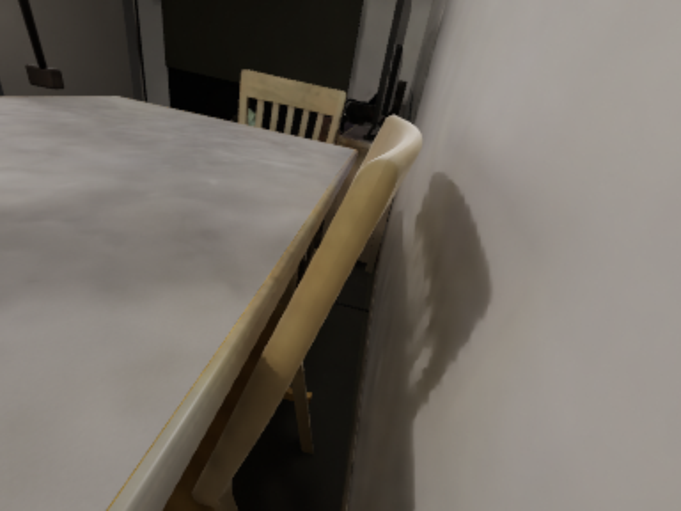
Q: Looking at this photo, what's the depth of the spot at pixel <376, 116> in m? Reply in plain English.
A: Looks like 1.43 m.
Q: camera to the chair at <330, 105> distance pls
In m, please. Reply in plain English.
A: 1.29 m, roughly.
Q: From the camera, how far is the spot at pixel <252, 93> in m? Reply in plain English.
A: I'd say 1.30 m.
